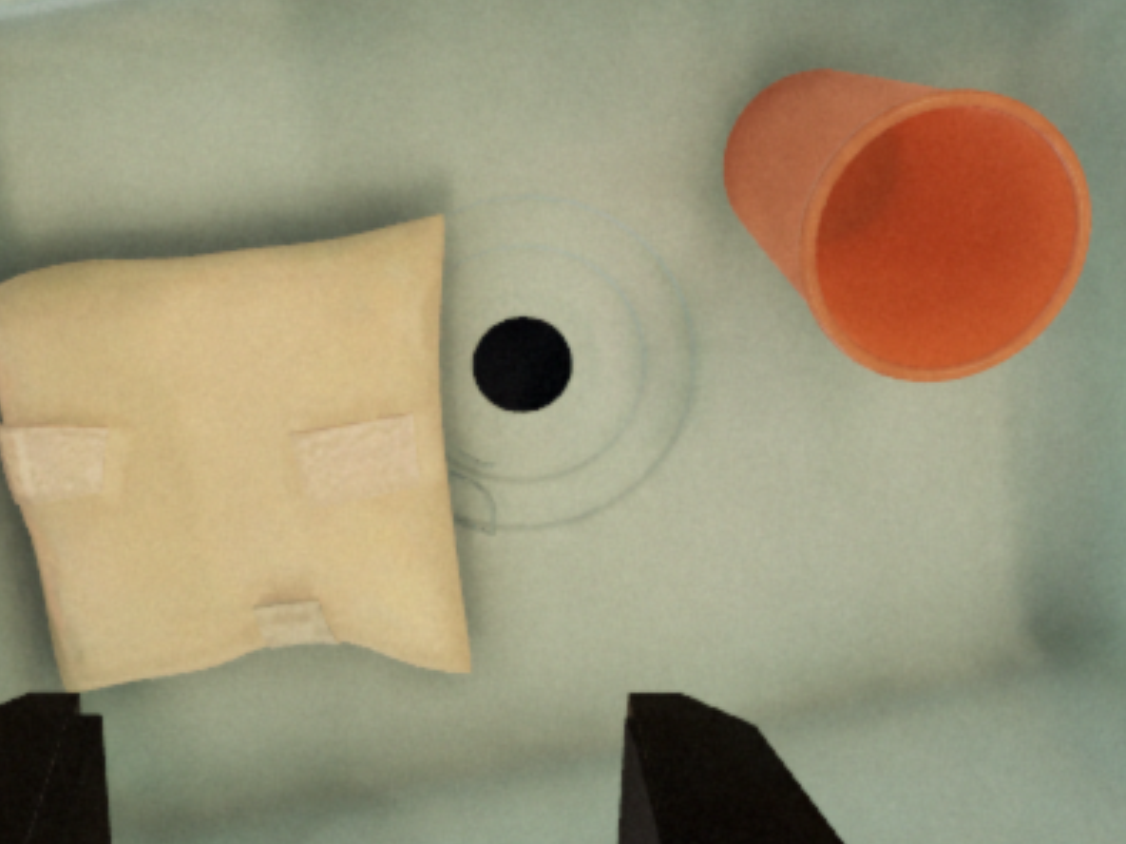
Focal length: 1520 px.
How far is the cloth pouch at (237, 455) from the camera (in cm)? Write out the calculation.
True span ≈ 7.2 cm
Edges: (5, 470), (444, 443)
Span in pixels = sqrt((444 - 5)^2 + (470 - 443)^2) = 440 px
Depth = focal length * true span / span in pixels = 1520 * 7.2 / 440 = 24.9 cm
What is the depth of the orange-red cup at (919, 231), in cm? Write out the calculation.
True span ≈ 5.4 cm
Edges: (732, 206), (1085, 255)
Span in pixels = sqrt((1085 - 732)^2 + (255 - 206)^2) = 356 px
Depth = focal length * true span / span in pixels = 1520 * 5.4 / 356 = 23.1 cm
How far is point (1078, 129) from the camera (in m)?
0.251
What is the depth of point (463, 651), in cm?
27.0
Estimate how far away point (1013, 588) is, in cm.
28.7
